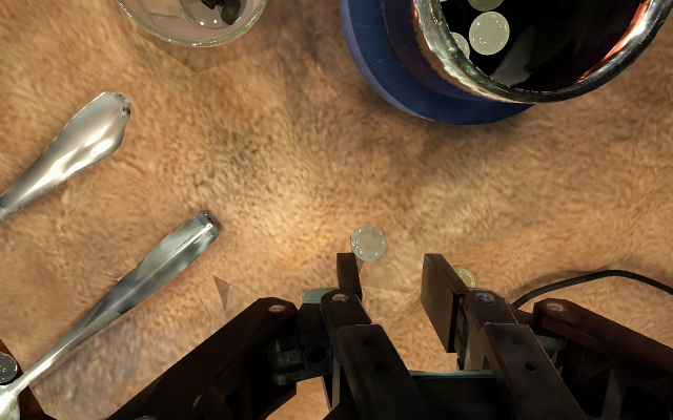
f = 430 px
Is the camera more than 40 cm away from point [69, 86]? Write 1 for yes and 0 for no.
0
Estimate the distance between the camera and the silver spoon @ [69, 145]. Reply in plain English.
The silver spoon @ [69, 145] sits 19.4 cm from the camera.
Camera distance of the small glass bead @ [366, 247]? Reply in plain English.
The estimated depth of the small glass bead @ [366, 247] from the camera is 21.8 cm.
